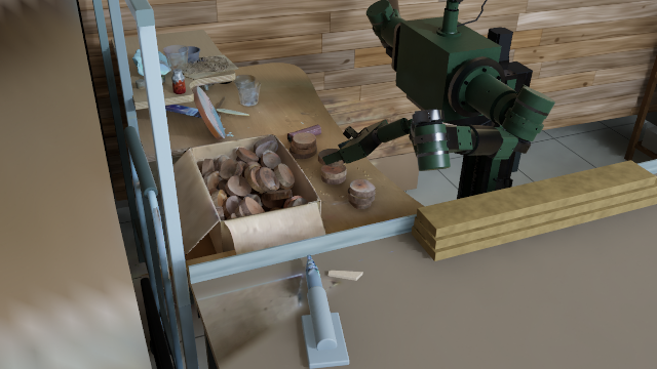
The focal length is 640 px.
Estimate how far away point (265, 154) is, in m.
1.829
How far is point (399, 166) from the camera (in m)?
3.176
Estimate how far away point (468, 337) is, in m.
1.153
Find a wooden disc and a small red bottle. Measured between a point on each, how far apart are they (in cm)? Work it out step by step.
Wooden disc: pixel (306, 142), depth ~ 189.3 cm
Small red bottle: pixel (179, 83), depth ~ 185.2 cm
Offset in the image plane ~ 40.6 cm
Depth offset = 189.3 - 185.2 = 4.1 cm
Total distance = sqrt(offset in the image plane**2 + depth offset**2) = sqrt(40.6**2 + 4.1**2) = 40.8 cm
